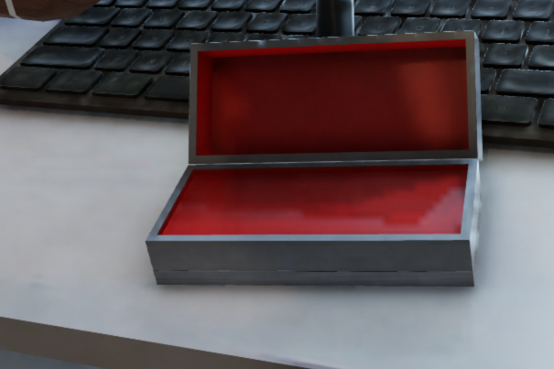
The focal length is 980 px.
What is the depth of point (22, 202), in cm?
38.0
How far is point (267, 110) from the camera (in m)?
0.366
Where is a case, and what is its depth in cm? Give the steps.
Location: (349, 143)
Edge pixels: (188, 137), (481, 139)
Size in pixels = sqrt((481 - 188)**2 + (139 - 137)**2) = 293 px
True size ~ 10.5 cm
Depth = focal length * true size / size in pixels = 980 * 10.5 / 293 = 35.1 cm
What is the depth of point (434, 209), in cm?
31.3
